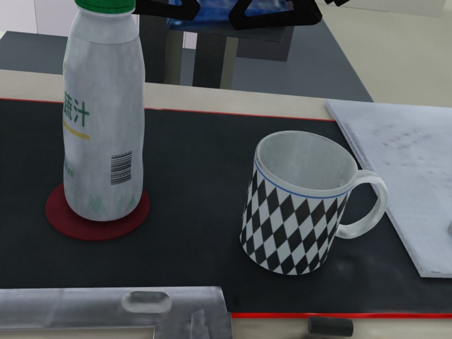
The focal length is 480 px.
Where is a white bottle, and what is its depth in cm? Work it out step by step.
Pixel: (113, 183)
Endpoints: (62, 111), (144, 111)
Size in the image = 144 - 62 = 82 px
Real size: about 6.0 cm
Distance = focal length * real size / size in the image = 480 * 6.0 / 82 = 35.1 cm
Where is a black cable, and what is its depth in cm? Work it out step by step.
Pixel: (329, 322)
Endpoints: (307, 324), (353, 328)
Size in the image = sqrt((353 - 307)^2 + (328 - 324)^2) = 46 px
Real size: about 3.2 cm
Distance = focal length * real size / size in the image = 480 * 3.2 / 46 = 33.4 cm
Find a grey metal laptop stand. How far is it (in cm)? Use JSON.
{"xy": [35, 311], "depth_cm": 33.3}
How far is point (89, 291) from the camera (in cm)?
35.2
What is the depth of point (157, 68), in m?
0.769
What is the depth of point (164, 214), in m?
0.431
